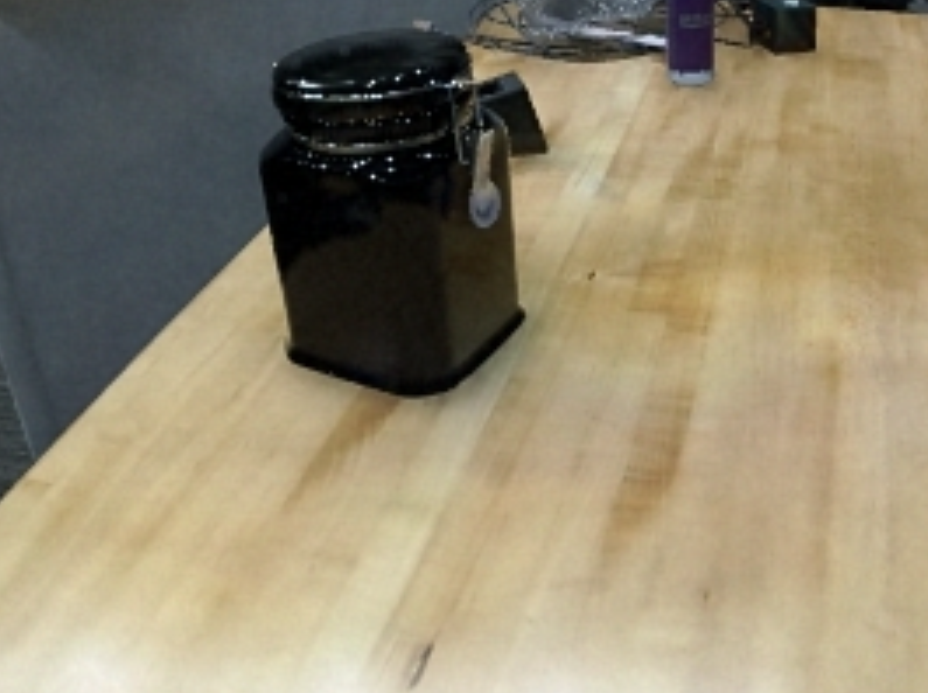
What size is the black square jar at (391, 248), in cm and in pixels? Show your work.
Actual span ≈ 20.1 cm
Edge pixels: (373, 31), (405, 398)
Apparent span = sqrt((405 - 373)^2 + (398 - 31)^2) = 368 px
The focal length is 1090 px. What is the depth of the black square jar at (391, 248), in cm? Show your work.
Depth = focal length * actual span / apparent span = 1090 * 20.1 / 368 = 59.5 cm
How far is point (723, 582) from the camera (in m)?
0.457
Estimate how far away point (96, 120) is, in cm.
126.2
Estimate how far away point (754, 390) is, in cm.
58.1
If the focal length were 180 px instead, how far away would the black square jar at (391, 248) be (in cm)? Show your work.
Depth = focal length * actual span / apparent span = 180 * 20.1 / 368 = 9.8 cm
